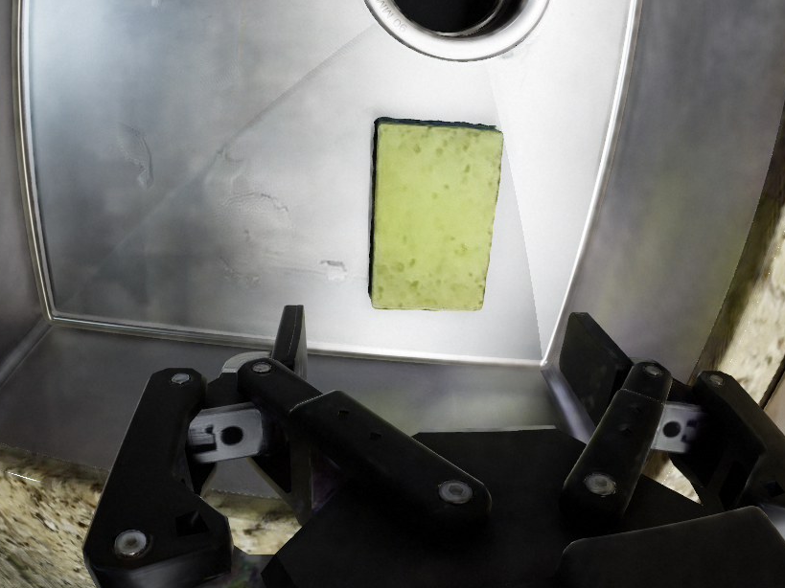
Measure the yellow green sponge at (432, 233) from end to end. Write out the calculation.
True span ≈ 11.7 cm
Edges: (428, 310), (439, 120)
Apparent span = √((439 − 428)² + (310 − 120)²) = 190 px
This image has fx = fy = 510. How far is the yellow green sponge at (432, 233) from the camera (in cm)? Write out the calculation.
Distance from the camera = focal length × true span / apparent span = 510 × 11.7 / 190 = 31.4 cm
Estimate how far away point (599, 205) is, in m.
0.298
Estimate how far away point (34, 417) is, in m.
0.260
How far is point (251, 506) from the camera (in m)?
0.231
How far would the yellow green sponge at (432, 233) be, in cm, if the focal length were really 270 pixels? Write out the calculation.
Distance from the camera = focal length × true span / apparent span = 270 × 11.7 / 190 = 16.6 cm
